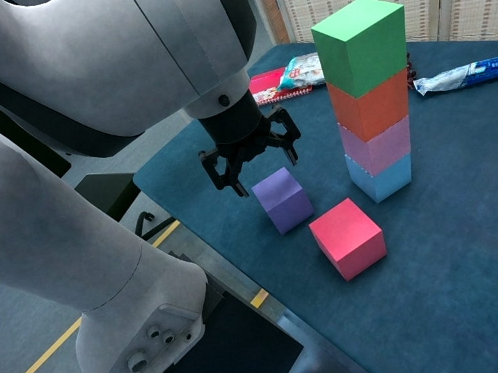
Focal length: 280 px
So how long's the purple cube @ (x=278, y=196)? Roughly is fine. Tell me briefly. 0.10 m or so.
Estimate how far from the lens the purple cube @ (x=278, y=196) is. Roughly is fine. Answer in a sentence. Its depth is about 0.45 m.
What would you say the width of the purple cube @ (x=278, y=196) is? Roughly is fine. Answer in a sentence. That'd be about 0.07 m.
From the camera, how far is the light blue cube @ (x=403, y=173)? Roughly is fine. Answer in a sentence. I'd say 0.44 m.
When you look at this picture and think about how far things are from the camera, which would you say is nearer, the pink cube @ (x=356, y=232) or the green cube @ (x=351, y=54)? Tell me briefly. The green cube, by the look of it.
